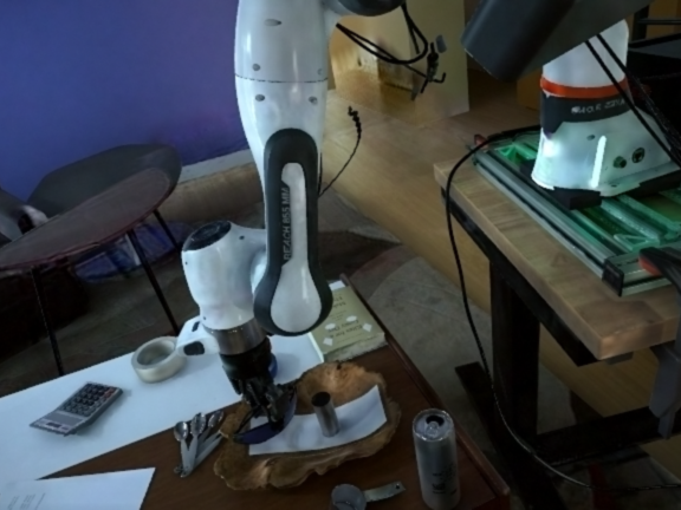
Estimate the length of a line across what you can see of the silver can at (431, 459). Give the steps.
Actual span ≈ 5.5 cm
Edges: (417, 461), (457, 457)
Span in the image = √((457 − 417)² + (461 − 457)²) = 40 px
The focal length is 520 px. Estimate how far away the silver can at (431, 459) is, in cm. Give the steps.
Distance from the camera = focal length × actual span ÷ span in the image = 520 × 5.5 ÷ 40 = 71.5 cm
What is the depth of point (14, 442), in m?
1.01
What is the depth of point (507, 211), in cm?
86.2
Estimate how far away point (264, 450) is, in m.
0.86
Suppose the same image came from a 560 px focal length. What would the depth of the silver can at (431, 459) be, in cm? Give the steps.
Distance from the camera = focal length × actual span ÷ span in the image = 560 × 5.5 ÷ 40 = 77.0 cm
